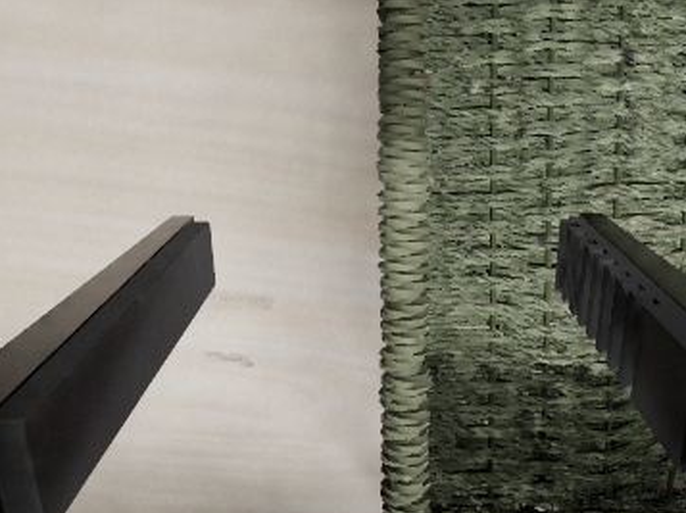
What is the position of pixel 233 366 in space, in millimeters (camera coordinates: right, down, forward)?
(-43, 44, 255)

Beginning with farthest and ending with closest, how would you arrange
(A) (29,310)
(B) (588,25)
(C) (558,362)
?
(A) (29,310), (C) (558,362), (B) (588,25)

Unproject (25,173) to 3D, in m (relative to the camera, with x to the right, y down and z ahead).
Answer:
(-0.123, -0.034, 0.246)

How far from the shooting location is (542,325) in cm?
23.3

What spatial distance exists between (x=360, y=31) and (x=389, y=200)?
13.3 cm

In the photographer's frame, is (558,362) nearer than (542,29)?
No

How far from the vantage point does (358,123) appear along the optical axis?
0.765 feet

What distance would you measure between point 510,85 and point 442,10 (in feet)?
0.122

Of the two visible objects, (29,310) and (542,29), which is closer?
(542,29)

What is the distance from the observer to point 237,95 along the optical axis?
0.234 metres

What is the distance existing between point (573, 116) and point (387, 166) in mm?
136

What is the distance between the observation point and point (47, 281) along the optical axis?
0.832 ft

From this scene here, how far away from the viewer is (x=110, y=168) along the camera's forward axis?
0.243m

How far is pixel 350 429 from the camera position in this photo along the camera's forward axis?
0.843ft

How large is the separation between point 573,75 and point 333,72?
0.090 metres

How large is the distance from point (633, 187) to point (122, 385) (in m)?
0.208

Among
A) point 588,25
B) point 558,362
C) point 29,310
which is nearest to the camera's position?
point 588,25

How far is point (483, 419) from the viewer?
246 mm

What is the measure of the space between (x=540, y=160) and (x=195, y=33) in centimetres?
14.0

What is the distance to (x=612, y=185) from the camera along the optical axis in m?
0.230

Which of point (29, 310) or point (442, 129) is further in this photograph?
point (29, 310)

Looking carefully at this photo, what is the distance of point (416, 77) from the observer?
112mm

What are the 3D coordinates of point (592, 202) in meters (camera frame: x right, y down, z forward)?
(0.098, -0.021, 0.227)
